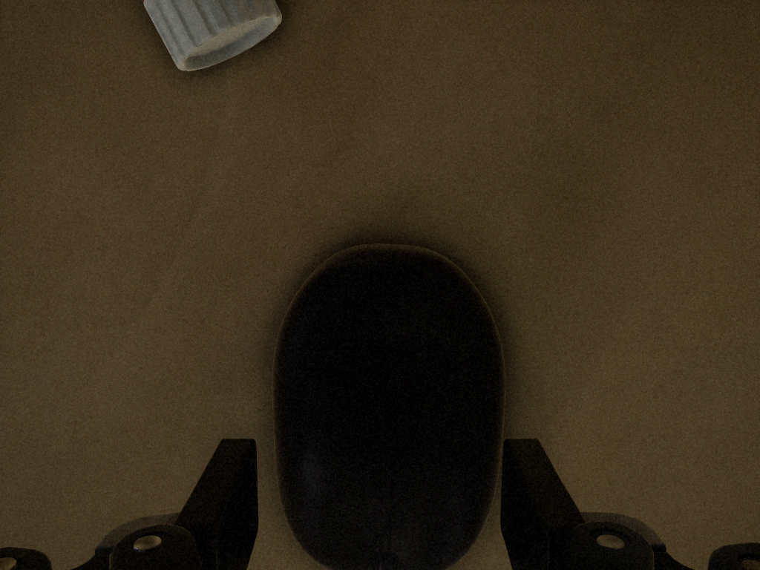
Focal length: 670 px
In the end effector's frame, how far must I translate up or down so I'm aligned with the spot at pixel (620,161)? It's 6.8 cm up in the gripper's frame.
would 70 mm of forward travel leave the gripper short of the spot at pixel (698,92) No
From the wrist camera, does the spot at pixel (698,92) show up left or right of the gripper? Right.
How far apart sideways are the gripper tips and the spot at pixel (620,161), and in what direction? I'd say 6.7 cm right.
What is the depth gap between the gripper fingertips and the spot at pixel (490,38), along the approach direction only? About 5.2 cm along the axis.
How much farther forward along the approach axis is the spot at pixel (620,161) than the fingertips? 5.3 cm ahead.
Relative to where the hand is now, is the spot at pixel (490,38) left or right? My answer: right.
